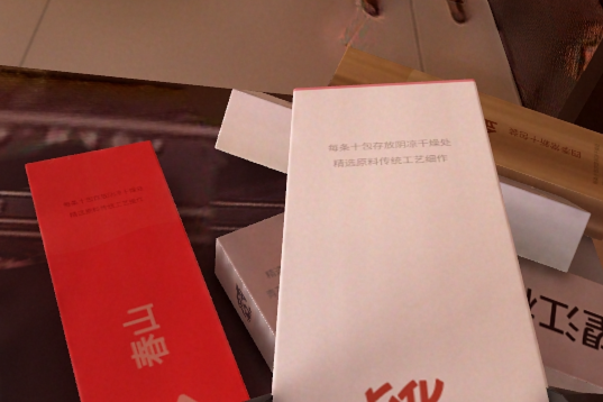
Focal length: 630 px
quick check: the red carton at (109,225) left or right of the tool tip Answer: Looks like left.
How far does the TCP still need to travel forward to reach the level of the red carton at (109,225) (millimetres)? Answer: Estimated 202 millimeters.
